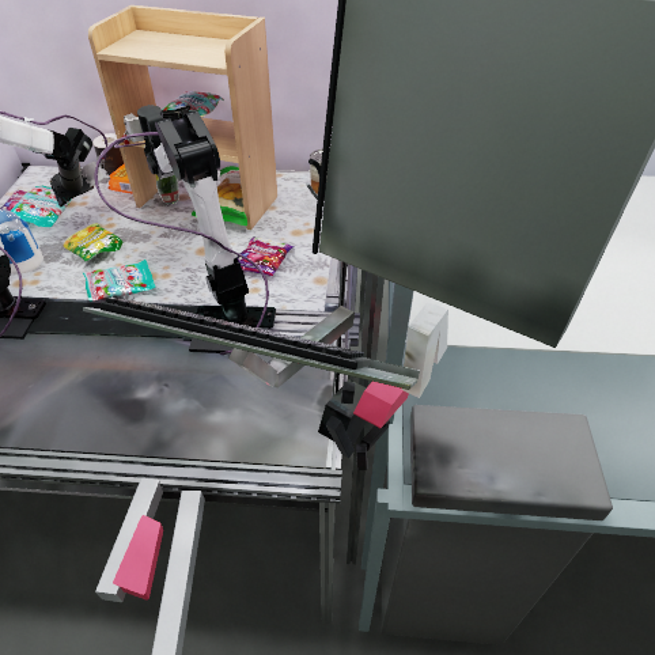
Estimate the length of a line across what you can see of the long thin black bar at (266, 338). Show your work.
Actual size: about 37.5 cm
Edges: (106, 301), (369, 363)
Apparent size = sqrt((369 - 106)^2 + (363 - 301)^2) = 270 px
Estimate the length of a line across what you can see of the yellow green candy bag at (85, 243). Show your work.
Actual size: about 13.9 cm
Edges: (68, 250), (114, 233)
Apparent size = sqrt((114 - 68)^2 + (250 - 233)^2) = 49 px
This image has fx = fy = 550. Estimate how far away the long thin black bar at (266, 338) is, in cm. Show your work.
Distance = focal length * actual size / apparent size = 550 * 37.5 / 270 = 76.4 cm
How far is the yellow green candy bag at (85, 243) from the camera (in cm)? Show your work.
Distance = focal length * actual size / apparent size = 550 * 13.9 / 49 = 156.0 cm
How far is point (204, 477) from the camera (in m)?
1.087
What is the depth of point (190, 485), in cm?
107.6
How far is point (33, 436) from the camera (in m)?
1.163
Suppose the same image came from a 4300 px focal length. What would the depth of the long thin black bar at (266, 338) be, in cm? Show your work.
Distance = focal length * actual size / apparent size = 4300 * 37.5 / 270 = 597.2 cm
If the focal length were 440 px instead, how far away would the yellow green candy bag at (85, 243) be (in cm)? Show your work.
Distance = focal length * actual size / apparent size = 440 * 13.9 / 49 = 124.8 cm
